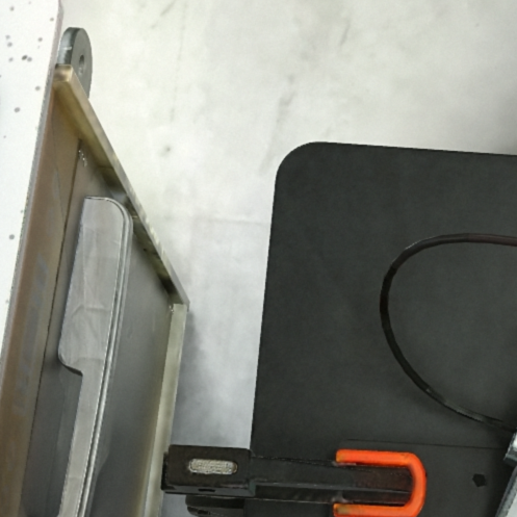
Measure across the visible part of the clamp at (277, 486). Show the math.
True size ≈ 10.9 cm
Endpoints: (161, 483), (425, 491)
Size in pixels = √((425 − 161)² + (491 − 483)²) = 264 px
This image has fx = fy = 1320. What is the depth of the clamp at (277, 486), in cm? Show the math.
Depth = focal length × true size / size in pixels = 1320 × 10.9 / 264 = 54.5 cm
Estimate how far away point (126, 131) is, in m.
1.405
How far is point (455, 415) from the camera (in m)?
0.581
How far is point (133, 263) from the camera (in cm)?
110.1
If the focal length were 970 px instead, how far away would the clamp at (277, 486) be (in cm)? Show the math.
Depth = focal length × true size / size in pixels = 970 × 10.9 / 264 = 40.0 cm
